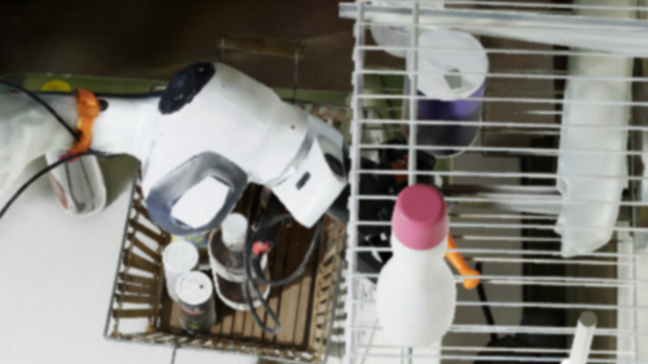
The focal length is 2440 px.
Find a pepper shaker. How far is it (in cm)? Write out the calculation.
Location: (197, 292)
Edge pixels: (178, 304), (213, 300)
Size in pixels = sqrt((213 - 178)^2 + (304 - 300)^2) = 35 px
Physical size ≈ 4.2 cm
Depth = focal length * physical size / size in pixels = 2440 * 4.2 / 35 = 292.8 cm
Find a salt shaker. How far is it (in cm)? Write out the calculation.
Location: (185, 258)
Edge pixels: (165, 273), (198, 267)
Size in pixels = sqrt((198 - 165)^2 + (273 - 267)^2) = 34 px
Physical size ≈ 4.0 cm
Depth = focal length * physical size / size in pixels = 2440 * 4.0 / 34 = 287.1 cm
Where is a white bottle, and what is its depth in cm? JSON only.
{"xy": [416, 274], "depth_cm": 200.4}
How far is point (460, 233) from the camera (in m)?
3.878
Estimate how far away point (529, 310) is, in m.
3.786
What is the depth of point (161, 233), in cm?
288.7
